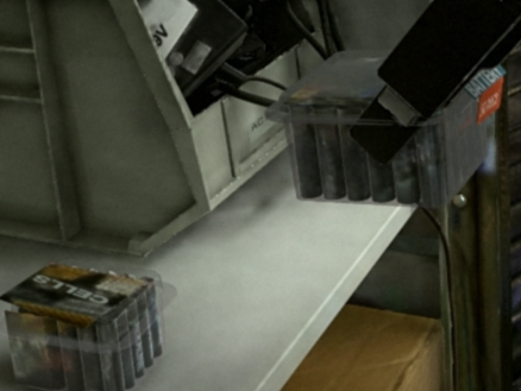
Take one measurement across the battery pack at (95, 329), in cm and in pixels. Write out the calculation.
Real span: about 8.4 cm
Opposite edges: (4, 312), (165, 342)
Span in the image = sqrt((165 - 4)^2 + (342 - 312)^2) = 164 px
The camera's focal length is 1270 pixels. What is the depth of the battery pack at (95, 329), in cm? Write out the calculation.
Distance = focal length * real span / span in the image = 1270 * 8.4 / 164 = 65.0 cm
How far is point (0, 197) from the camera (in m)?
0.821
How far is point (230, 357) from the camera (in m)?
0.643
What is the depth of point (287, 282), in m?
0.712
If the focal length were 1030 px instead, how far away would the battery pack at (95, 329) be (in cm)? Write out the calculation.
Distance = focal length * real span / span in the image = 1030 * 8.4 / 164 = 52.8 cm
